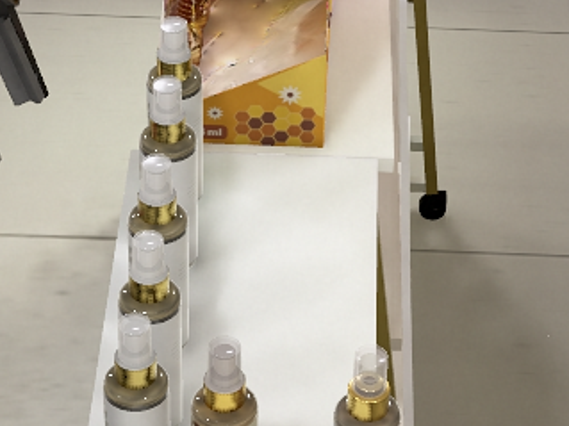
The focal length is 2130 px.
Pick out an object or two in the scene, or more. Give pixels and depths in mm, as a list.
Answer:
- lip oil display box (248, 32): 1814 mm

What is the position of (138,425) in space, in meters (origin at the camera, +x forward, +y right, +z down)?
(1.348, -0.092, 0.134)

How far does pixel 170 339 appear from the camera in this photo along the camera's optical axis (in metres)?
1.42

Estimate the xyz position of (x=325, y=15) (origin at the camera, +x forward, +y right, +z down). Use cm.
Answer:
(183.6, 3.5, -17.1)

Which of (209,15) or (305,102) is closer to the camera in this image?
(305,102)

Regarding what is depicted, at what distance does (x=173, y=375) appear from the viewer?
1.44 meters

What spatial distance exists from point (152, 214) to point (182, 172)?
3.66 inches

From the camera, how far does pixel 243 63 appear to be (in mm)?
1780

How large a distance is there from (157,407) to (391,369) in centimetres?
51.3

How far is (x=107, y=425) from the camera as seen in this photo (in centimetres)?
136.2

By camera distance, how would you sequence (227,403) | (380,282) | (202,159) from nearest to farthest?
(227,403), (202,159), (380,282)

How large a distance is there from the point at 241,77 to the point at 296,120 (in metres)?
0.08

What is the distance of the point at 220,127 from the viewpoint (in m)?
1.72

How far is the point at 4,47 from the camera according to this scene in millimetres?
1331

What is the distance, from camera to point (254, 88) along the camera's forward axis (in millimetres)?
1693

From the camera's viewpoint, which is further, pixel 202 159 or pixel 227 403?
pixel 202 159

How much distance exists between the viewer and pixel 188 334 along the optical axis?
1540mm

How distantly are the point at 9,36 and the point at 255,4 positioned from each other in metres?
0.55
